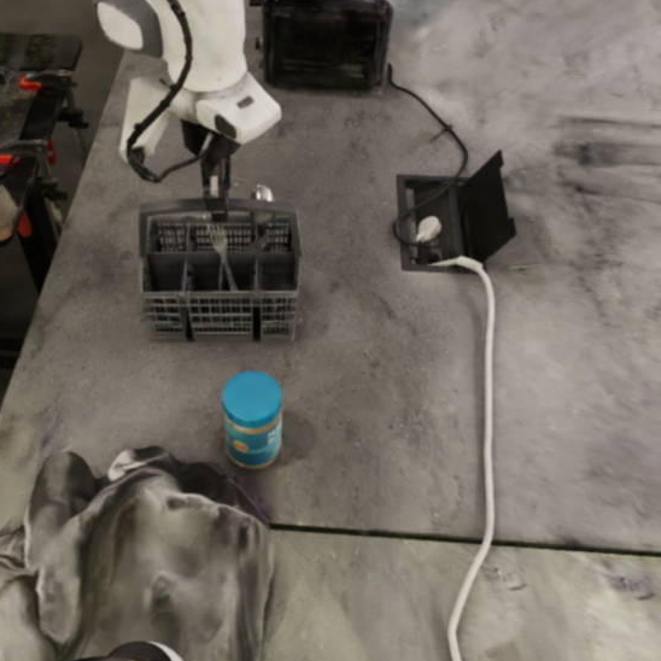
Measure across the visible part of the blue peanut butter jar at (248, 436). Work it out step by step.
Actual size ≈ 7.0 cm
Edge pixels: (225, 438), (281, 434)
Size in the image = √((281 - 225)² + (438 - 434)²) = 56 px
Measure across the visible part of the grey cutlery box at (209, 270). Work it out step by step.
Actual size ≈ 22.9 cm
Edge pixels: (139, 270), (301, 270)
Size in the image = 301 - 139 = 162 px
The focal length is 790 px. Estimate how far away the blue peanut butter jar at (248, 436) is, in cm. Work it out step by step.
Depth = focal length × actual size / size in the image = 790 × 7.0 / 56 = 98.8 cm
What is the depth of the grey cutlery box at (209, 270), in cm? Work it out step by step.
Depth = focal length × actual size / size in the image = 790 × 22.9 / 162 = 111.7 cm
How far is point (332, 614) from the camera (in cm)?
92.4
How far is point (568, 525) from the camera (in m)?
0.99
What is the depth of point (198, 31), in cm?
80.3
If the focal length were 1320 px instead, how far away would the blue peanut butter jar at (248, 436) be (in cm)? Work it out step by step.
Depth = focal length × actual size / size in the image = 1320 × 7.0 / 56 = 165.0 cm
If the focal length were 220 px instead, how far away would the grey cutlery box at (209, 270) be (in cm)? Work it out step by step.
Depth = focal length × actual size / size in the image = 220 × 22.9 / 162 = 31.1 cm
